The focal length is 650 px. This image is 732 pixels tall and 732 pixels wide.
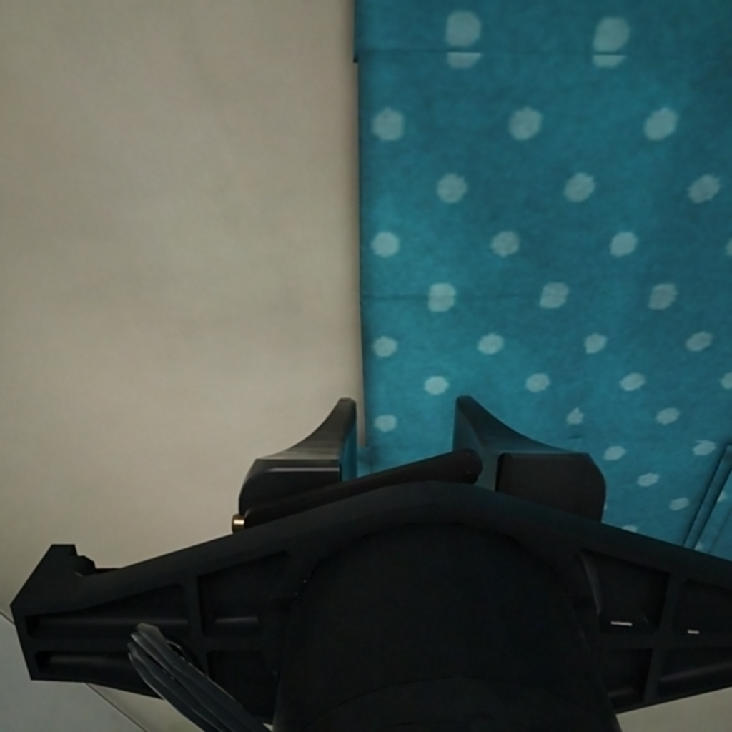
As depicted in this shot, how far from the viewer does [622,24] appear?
15.5 centimetres

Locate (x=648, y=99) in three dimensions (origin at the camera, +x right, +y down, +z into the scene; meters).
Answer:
(0.072, -0.069, 0.167)

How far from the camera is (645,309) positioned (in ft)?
0.69

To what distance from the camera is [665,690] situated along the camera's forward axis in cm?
13.6

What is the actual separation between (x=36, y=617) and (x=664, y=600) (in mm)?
124

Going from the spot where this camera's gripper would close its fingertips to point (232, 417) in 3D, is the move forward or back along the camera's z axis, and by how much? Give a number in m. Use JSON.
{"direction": "forward", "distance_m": 0.037}

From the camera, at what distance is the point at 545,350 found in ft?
0.73

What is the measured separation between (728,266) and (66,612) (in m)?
0.20

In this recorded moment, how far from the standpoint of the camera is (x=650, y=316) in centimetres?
21.4

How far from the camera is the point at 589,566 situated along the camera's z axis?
12.7cm

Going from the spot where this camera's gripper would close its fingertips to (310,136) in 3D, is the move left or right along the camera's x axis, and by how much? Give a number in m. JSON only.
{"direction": "left", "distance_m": 0.028}

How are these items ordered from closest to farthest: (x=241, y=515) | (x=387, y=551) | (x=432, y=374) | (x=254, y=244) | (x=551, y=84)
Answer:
(x=387, y=551), (x=241, y=515), (x=551, y=84), (x=254, y=244), (x=432, y=374)

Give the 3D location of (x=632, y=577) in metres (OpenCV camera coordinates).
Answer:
(0.053, 0.042, 0.129)

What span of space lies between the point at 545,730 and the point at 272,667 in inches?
2.62

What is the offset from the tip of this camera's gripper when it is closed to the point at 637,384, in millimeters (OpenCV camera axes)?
(85, -14, 21)

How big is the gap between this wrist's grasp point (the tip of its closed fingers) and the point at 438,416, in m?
0.03

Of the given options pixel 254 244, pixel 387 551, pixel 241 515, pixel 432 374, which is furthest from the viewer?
pixel 432 374

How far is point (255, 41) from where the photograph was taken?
162mm

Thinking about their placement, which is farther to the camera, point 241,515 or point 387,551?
point 241,515

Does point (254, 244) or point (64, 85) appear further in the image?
point (254, 244)

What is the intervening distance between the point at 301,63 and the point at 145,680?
0.471 ft

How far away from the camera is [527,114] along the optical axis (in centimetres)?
16.9

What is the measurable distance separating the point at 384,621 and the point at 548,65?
136mm

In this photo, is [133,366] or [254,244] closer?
[254,244]

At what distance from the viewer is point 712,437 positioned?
0.831 feet

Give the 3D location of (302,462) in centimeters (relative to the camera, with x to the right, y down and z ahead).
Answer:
(-1.4, 2.1, 14.0)

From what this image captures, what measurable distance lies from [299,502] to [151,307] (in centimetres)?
11.0
